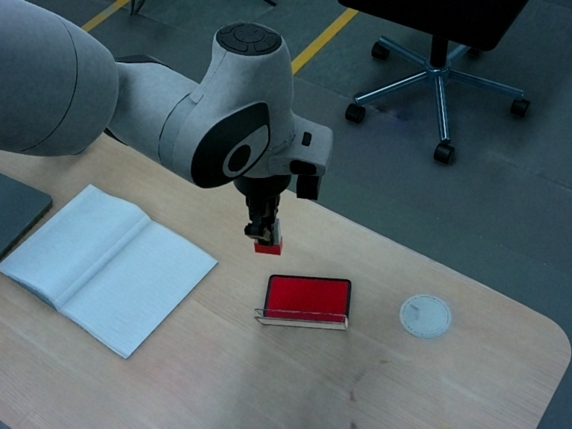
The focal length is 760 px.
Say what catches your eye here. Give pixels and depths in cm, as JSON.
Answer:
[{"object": "office chair", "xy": [463, 28], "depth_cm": 189.8}, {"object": "open white notebook", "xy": [131, 278], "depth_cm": 120.6}]

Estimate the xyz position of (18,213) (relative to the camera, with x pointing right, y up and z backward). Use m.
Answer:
(-0.453, 0.002, -1.296)

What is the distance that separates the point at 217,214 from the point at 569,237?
118.0 cm

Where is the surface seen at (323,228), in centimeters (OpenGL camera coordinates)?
(6.2, -2.3, -124.6)

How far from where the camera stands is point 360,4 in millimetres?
2026

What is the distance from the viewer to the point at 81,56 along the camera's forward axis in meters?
0.55

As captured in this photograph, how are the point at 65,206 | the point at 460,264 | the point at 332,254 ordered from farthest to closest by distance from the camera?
1. the point at 460,264
2. the point at 65,206
3. the point at 332,254

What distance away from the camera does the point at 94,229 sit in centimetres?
125.0

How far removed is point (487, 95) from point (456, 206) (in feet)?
1.59

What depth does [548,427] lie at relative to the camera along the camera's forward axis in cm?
172.2

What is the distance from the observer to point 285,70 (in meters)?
0.80

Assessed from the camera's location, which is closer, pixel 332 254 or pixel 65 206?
pixel 332 254

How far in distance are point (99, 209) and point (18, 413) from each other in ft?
1.20

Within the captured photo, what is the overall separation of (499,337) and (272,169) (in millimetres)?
452

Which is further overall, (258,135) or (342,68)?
(342,68)

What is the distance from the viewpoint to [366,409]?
3.414ft

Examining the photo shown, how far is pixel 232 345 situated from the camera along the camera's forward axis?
44.06 inches

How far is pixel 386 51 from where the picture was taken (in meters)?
2.55
